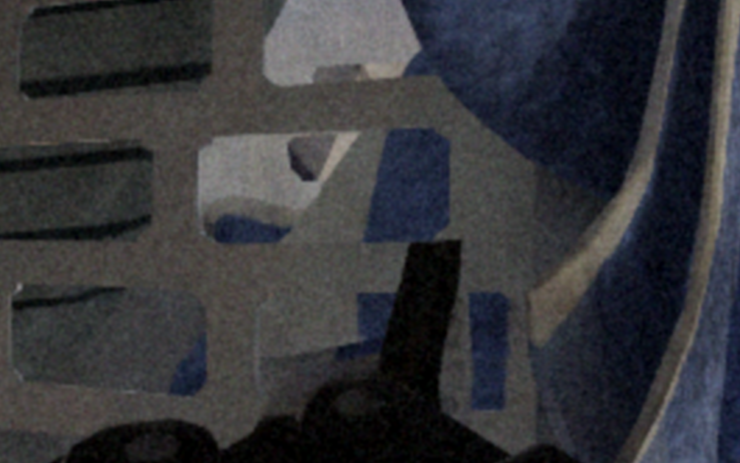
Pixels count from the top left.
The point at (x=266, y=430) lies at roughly 13 centimeters from the camera.
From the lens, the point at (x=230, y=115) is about 26 centimeters away.
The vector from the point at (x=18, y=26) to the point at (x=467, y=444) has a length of 22 centimeters.
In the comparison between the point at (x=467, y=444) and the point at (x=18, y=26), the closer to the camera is the point at (x=467, y=444).
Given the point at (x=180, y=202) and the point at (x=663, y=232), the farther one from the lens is the point at (x=180, y=202).
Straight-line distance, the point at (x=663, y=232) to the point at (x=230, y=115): 12 centimeters.
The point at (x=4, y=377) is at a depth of 29 centimeters.
